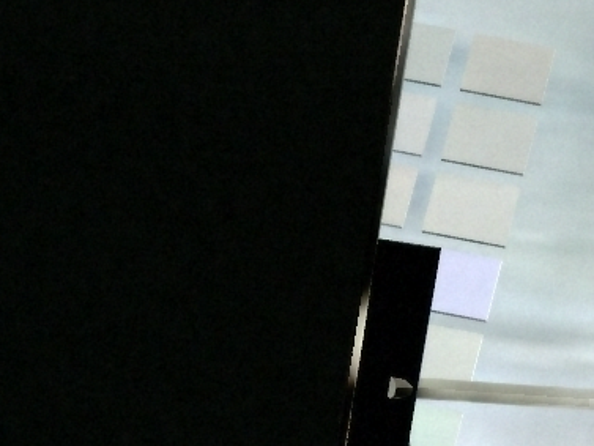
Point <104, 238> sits 0.776 m from the camera.
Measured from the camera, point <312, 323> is 0.776 m away.
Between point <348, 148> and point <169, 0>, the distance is 0.037 m.
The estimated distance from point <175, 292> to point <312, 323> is 0.023 m.
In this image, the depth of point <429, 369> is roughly 0.854 m.
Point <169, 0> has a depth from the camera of 0.771 m.
